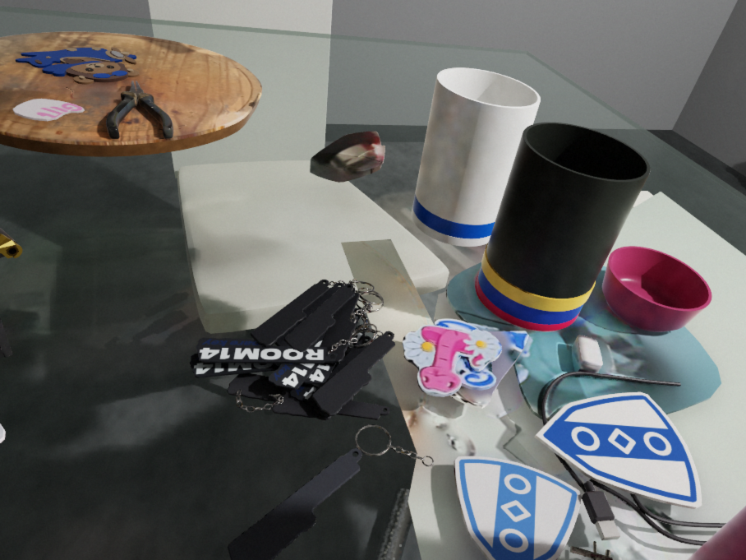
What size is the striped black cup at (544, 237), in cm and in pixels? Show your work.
Physical span ≈ 18.1 cm
Endpoints: (504, 319), (597, 130)
Apparent span = √((597 − 504)² + (319 − 130)²) = 211 px
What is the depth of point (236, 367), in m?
0.367
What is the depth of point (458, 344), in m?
0.416
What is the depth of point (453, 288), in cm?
49.3
